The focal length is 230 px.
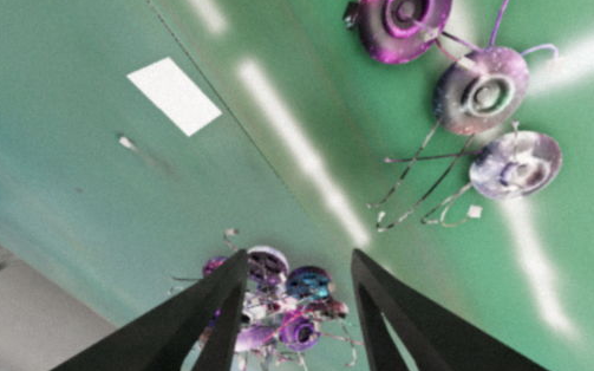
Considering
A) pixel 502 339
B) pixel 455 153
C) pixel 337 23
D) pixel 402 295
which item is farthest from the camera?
pixel 502 339

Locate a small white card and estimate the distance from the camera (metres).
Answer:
(176, 86), 0.150 metres

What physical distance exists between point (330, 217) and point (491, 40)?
0.14 m

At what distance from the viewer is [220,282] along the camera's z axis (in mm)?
77

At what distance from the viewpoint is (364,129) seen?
14.7 cm

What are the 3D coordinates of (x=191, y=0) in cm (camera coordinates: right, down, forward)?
(-5.9, -10.2, 13.0)

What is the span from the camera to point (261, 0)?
0.12 m

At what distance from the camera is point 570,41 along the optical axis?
11.5 centimetres

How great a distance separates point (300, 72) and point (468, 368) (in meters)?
0.14

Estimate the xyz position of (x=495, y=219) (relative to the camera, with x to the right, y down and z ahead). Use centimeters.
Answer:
(13.9, 2.4, 16.0)

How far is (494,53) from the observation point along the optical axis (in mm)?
111

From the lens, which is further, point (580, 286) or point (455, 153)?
point (580, 286)

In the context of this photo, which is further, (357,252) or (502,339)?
(502,339)

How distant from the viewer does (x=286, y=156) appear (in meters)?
0.16

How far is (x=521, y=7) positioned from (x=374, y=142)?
8.7cm

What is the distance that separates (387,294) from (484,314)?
0.688 ft

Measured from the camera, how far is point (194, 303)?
63mm

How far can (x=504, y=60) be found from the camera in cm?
11.0
